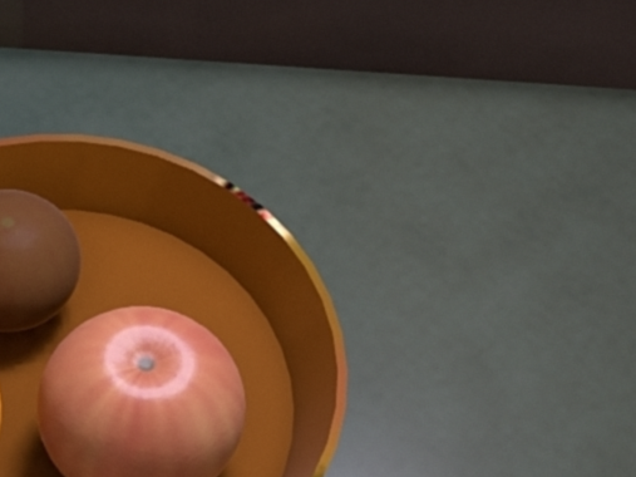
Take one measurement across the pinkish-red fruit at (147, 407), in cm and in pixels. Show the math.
Actual size: about 8.3 cm
Edges: (36, 407), (245, 407)
Size in pixels = 245 - 36 = 209 px
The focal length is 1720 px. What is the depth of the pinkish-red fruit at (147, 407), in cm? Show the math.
Depth = focal length * actual size / size in pixels = 1720 * 8.3 / 209 = 68.3 cm
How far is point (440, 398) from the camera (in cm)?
83.1
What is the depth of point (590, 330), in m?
0.861
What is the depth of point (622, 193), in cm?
91.6
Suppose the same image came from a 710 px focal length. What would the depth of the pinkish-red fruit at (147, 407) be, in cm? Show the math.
Depth = focal length * actual size / size in pixels = 710 * 8.3 / 209 = 28.2 cm
